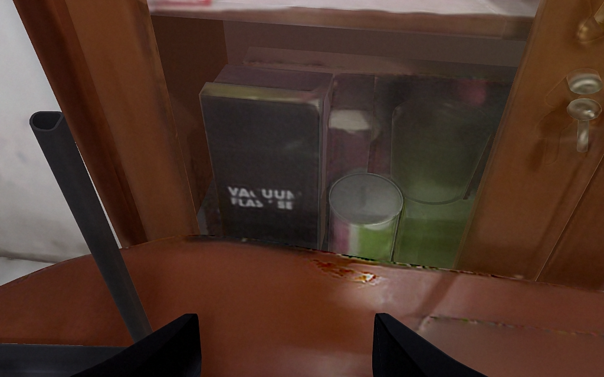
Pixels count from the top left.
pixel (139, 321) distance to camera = 12.0 in
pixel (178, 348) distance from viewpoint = 3.7 in
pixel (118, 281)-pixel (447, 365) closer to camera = Pixel (447, 365)
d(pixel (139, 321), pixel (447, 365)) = 10.4 in
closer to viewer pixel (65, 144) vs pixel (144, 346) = Pixel (144, 346)
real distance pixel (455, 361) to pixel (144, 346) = 2.0 in
